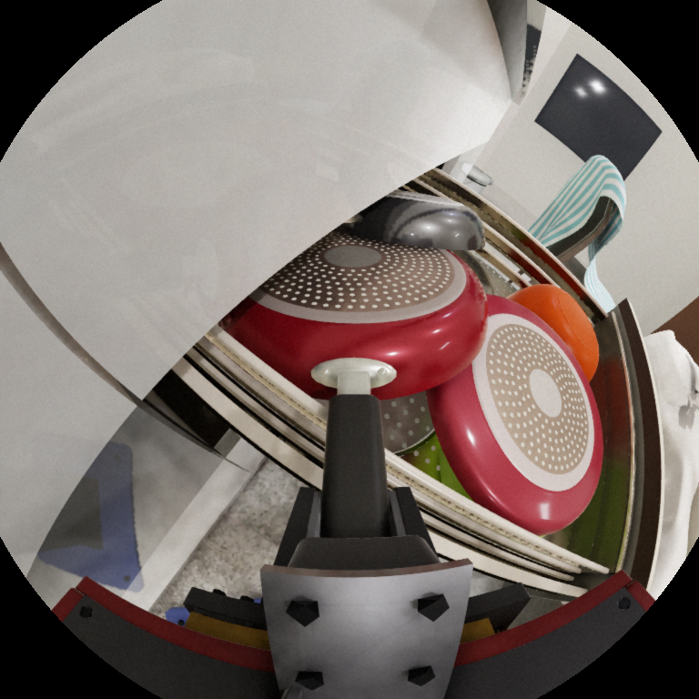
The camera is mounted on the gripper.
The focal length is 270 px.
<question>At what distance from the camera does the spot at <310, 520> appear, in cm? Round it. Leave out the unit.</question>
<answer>9</answer>
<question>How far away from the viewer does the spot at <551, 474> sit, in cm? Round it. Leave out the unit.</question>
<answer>16</answer>
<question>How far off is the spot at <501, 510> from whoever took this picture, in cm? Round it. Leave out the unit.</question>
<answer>15</answer>
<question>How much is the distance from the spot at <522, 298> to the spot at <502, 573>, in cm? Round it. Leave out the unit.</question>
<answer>37</answer>
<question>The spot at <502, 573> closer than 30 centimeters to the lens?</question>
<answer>yes</answer>
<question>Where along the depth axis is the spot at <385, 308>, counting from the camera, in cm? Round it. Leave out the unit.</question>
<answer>17</answer>
